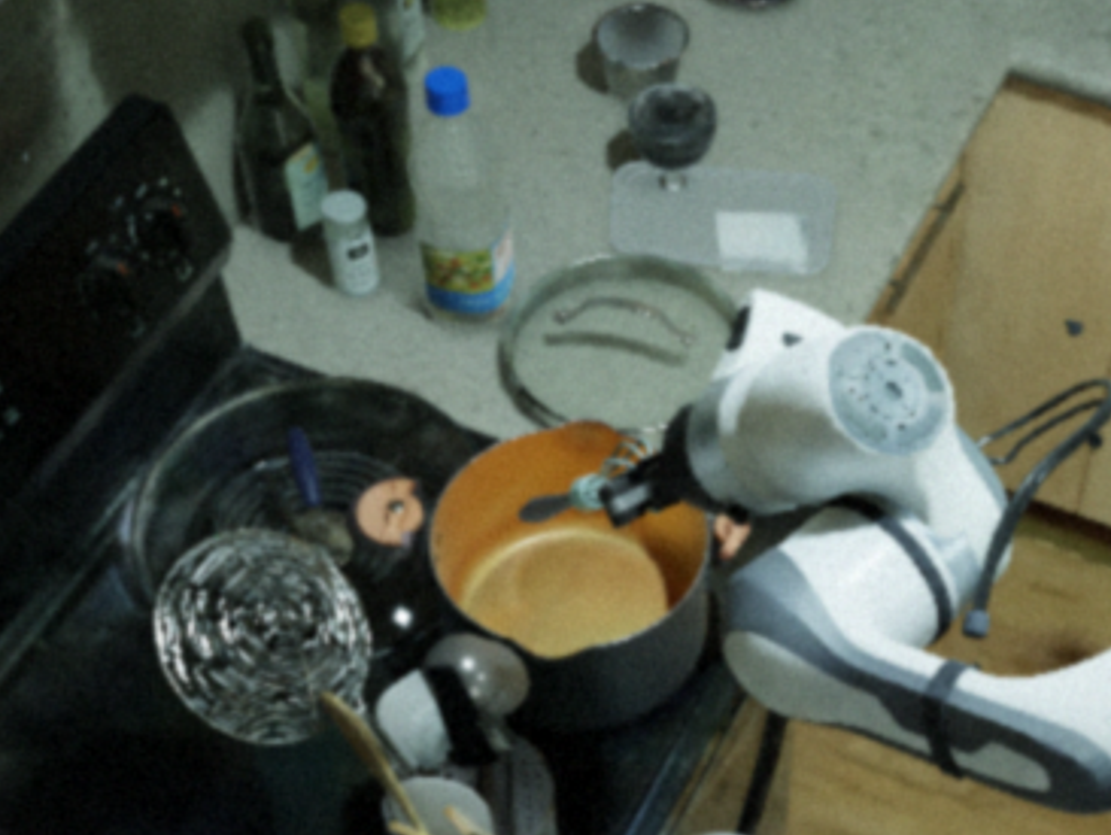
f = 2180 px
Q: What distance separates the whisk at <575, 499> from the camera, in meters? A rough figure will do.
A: 1.5m
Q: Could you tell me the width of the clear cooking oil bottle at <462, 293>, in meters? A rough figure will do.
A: 0.1m
